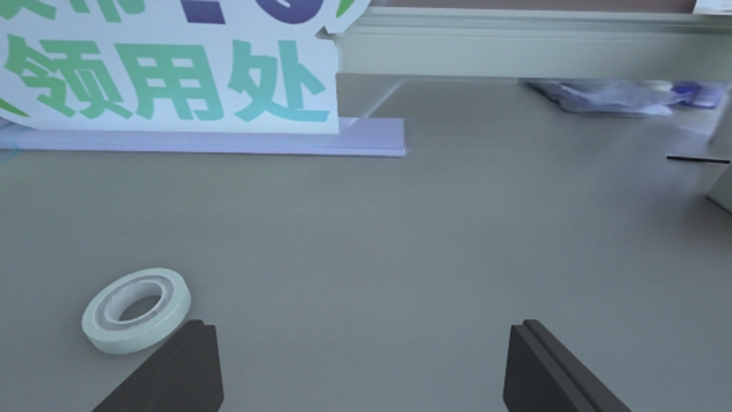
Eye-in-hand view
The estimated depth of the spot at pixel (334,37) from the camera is 30 cm.
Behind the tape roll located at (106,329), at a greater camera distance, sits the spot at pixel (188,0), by 11 cm.
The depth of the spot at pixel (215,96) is 34 cm.
